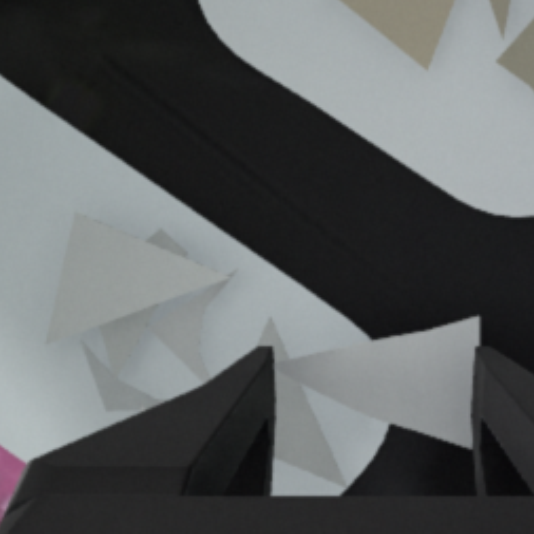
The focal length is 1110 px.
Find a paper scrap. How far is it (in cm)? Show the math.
Location: (406, 389)
Opposite edges: (276, 371), (472, 383)
Span in pixels = √((472 − 276)² + (383 − 371)²) = 196 px
Actual span ≈ 3.5 cm
Distance = focal length × actual span / span in pixels = 1110 × 3.5 / 196 = 19.8 cm
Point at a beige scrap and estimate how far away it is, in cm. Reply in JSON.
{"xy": [412, 15], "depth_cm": 19.5}
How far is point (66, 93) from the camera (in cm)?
22.0
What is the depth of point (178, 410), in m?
0.147
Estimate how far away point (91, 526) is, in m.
0.114
